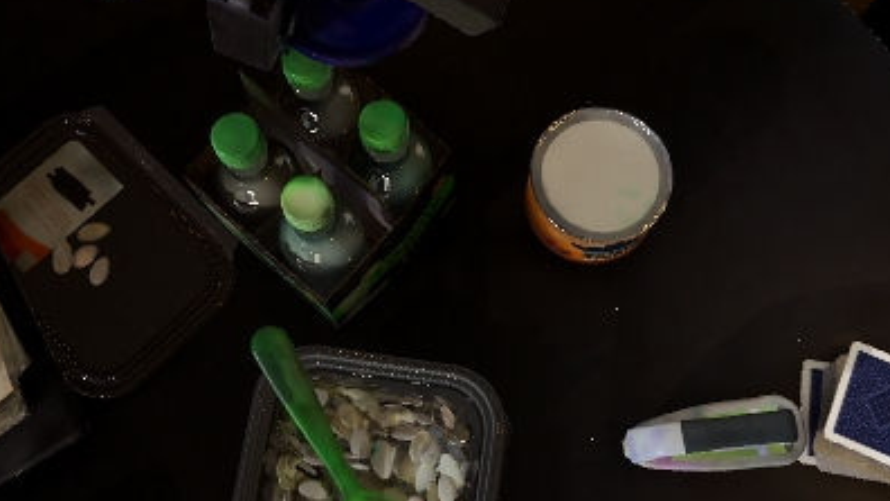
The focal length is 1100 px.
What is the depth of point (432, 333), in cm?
69.6
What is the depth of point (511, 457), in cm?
67.1
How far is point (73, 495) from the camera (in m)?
0.666
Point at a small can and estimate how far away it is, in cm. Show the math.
Location: (614, 248)
Opposite edges: (598, 108), (598, 265)
Size in pixels = 265 - 108 = 157 px
Actual size ≈ 10.0 cm
Distance = focal length * actual size / size in pixels = 1100 * 10.0 / 157 = 70.1 cm
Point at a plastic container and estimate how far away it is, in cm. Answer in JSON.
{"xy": [369, 369], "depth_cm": 62.9}
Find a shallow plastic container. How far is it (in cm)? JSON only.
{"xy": [158, 288], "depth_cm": 70.2}
